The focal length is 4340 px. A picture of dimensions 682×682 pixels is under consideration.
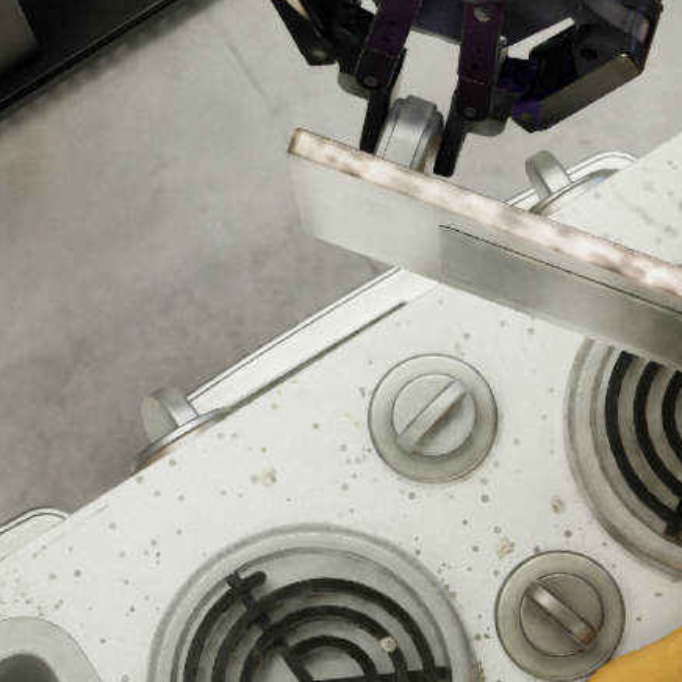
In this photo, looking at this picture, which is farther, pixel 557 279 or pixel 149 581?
pixel 149 581

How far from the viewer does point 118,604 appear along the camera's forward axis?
5.815 ft

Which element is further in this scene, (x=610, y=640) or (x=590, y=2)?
(x=610, y=640)

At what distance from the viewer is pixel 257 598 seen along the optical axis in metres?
1.76

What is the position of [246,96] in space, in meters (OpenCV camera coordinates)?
(-0.052, -0.134, 2.378)

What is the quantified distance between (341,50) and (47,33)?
0.96 metres

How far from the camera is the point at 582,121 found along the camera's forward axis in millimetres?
2371

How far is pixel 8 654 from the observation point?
1.77 m

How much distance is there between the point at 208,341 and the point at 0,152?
155mm

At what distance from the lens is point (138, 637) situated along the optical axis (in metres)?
1.77

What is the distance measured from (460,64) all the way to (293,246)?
98.4 cm

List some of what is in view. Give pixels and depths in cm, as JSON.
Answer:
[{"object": "oven knob", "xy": [168, 412], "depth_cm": 181.7}, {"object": "hob knob", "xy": [438, 409], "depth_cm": 175.8}, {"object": "microwave door", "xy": [560, 288], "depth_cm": 144.2}]

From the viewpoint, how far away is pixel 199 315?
7.749 feet

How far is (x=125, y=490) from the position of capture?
177.9cm

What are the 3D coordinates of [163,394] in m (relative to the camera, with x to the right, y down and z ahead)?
(-0.075, 0.023, 1.824)

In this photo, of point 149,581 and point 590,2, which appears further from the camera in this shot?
point 149,581

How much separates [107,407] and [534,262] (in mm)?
968

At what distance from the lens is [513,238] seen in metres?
1.38
